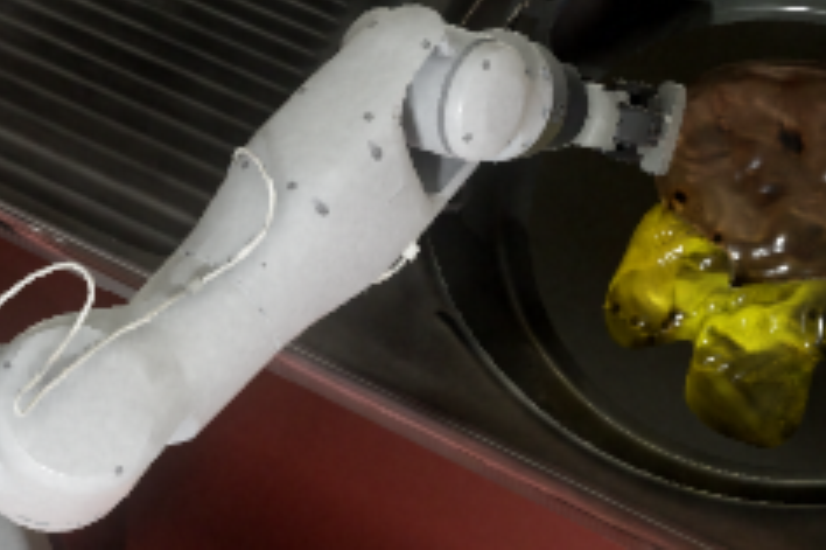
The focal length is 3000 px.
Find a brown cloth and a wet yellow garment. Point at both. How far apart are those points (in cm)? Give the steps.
Brown cloth: pixel (789, 141), depth ≈ 199.8 cm
Wet yellow garment: pixel (785, 327), depth ≈ 195.4 cm
Difference across the image ≈ 12.0 cm
Depth difference = 199.8 − 195.4 = 4.4 cm
Straight-line distance = √(difference across the image² + depth difference²) = √(12.0² + 4.4²) = 12.8 cm
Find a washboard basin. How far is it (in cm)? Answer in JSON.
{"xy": [85, 57], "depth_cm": 207.5}
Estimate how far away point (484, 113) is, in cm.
175.6
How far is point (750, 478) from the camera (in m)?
1.889
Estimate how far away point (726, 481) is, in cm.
188.0
